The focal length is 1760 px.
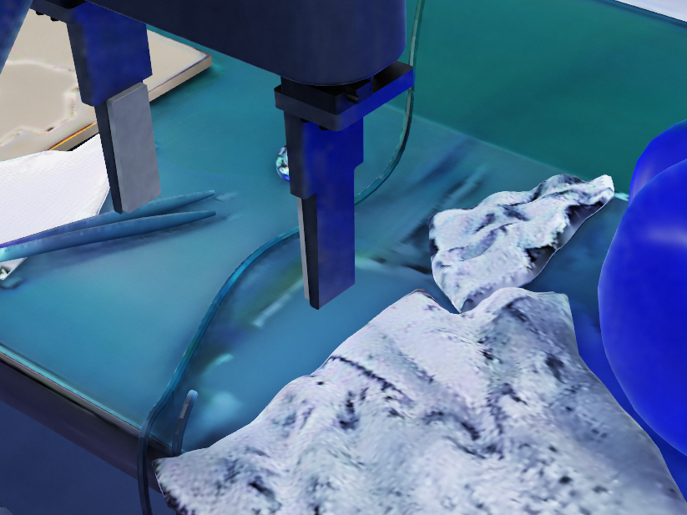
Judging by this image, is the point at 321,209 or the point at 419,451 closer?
the point at 321,209

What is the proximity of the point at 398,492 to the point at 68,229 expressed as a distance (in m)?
0.247

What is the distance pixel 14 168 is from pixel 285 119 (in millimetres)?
341

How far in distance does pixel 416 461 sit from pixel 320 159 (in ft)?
0.491

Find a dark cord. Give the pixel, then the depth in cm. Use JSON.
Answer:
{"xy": [159, 404], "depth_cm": 72.5}

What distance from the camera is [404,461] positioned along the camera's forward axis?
668mm

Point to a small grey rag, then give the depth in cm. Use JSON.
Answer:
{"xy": [470, 268], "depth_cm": 77.9}

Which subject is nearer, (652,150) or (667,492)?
(667,492)

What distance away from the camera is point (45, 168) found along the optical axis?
0.873 meters

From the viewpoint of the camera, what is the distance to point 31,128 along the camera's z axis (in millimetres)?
903

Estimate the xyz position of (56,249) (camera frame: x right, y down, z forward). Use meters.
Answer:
(-0.134, -0.004, 0.821)

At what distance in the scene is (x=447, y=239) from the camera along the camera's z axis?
0.800 meters

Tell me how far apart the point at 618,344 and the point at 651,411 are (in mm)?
28

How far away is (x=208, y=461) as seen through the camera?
683 mm

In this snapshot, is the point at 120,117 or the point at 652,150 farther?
the point at 652,150

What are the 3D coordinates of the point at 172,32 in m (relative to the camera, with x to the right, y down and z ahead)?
(-0.055, -0.072, 0.567)

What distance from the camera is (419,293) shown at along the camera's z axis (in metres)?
0.766

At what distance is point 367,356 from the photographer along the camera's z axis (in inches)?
28.47

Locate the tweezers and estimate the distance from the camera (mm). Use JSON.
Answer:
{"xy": [76, 234], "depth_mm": 820}

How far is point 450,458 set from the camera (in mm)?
665
